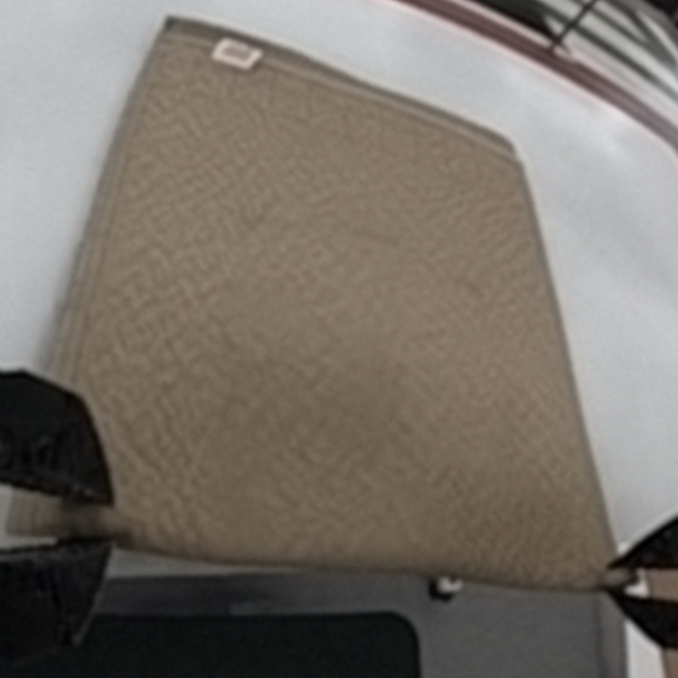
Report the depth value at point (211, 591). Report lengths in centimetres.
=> 94.1 centimetres
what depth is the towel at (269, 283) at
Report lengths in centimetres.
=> 30.4 centimetres
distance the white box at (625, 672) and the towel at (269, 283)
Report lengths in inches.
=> 55.8 inches
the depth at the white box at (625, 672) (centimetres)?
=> 114.5 centimetres
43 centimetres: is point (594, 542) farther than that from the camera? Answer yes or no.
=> no
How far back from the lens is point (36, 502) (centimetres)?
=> 17.6 centimetres
